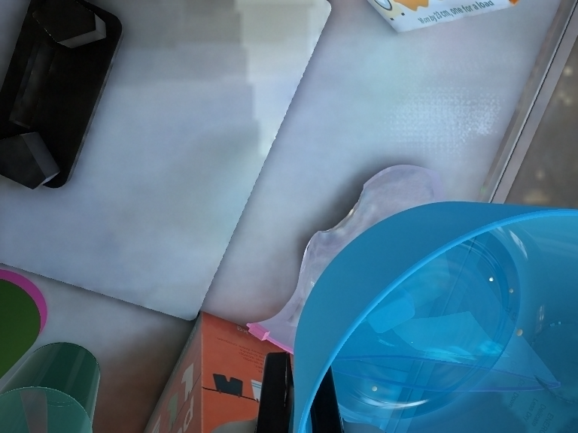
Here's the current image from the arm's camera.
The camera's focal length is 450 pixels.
- Tell me how far into the scene the black plastic holder @ (81, 28) sits, measured from the camera. Give it in cm. No need to be exact.
- 29 centimetres
- Give me the range from the camera to the point at (65, 340). Give it in cm. No need to be exact.
- 39 centimetres
- What's the range from the camera to the point at (357, 59) (cm)? No need to be exact.
- 39 centimetres
- Estimate how far from the lens the point at (171, 282) is. Give it in cm. No need to be exact.
- 39 centimetres
- In this picture, how far from the camera is the point at (230, 248) (cm)? No need to be exact.
- 40 centimetres
- Camera distance of the point at (91, 307) (cm)? No need to be exact.
- 39 centimetres
- How far is the point at (357, 59) from the point at (65, 340) (cm)? No need to be exact.
- 35 centimetres
